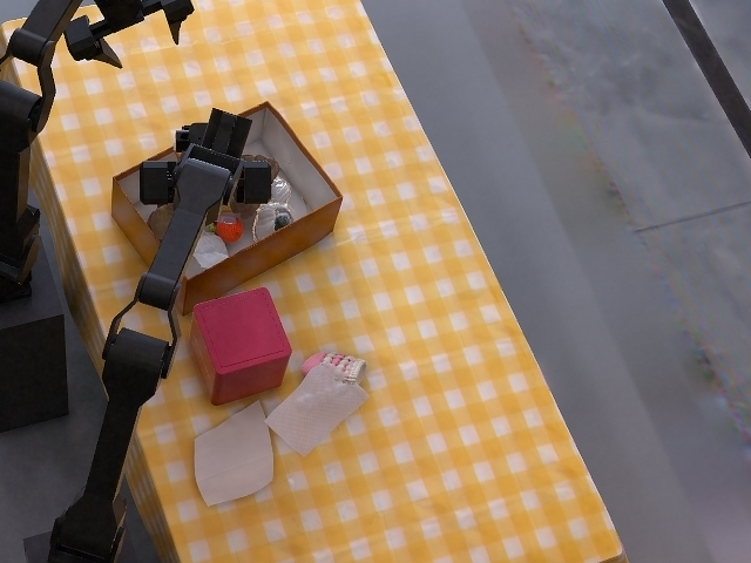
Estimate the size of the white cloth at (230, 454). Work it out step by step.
Real size ≈ 11.7 cm
Endpoints: (194, 467), (270, 441)
Apparent size = sqrt((270 - 194)^2 + (467 - 441)^2) = 80 px
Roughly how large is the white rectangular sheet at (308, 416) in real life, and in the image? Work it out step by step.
Real size ≈ 12.3 cm
Endpoints: (285, 442), (342, 380)
Apparent size = sqrt((342 - 285)^2 + (442 - 380)^2) = 84 px
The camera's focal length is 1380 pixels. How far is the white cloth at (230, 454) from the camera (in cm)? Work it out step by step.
Distance = focal length * real size / apparent size = 1380 * 11.7 / 80 = 201.8 cm
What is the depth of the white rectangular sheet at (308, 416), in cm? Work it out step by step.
Distance = focal length * real size / apparent size = 1380 * 12.3 / 84 = 202.1 cm
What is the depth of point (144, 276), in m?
1.681
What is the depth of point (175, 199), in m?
1.782
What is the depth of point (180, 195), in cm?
176.2
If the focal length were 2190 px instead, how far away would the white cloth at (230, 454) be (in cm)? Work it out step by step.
Distance = focal length * real size / apparent size = 2190 * 11.7 / 80 = 320.3 cm
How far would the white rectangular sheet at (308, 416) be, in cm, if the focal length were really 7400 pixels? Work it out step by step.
Distance = focal length * real size / apparent size = 7400 * 12.3 / 84 = 1083.6 cm
